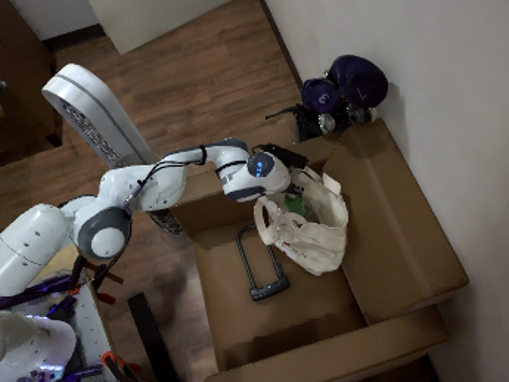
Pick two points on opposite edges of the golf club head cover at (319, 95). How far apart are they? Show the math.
Real size ~ 10.5 cm
Endpoints: (311, 78), (328, 111)
Apparent size = sqrt((328 - 311)**2 + (111 - 78)**2) = 37 px
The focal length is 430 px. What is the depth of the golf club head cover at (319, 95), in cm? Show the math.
Depth = focal length * real size / apparent size = 430 * 10.5 / 37 = 122.0 cm
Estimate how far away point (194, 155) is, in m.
1.107
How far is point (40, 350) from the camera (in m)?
1.051
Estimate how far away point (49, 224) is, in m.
0.879
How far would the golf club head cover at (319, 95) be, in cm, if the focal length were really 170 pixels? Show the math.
Depth = focal length * real size / apparent size = 170 * 10.5 / 37 = 48.2 cm
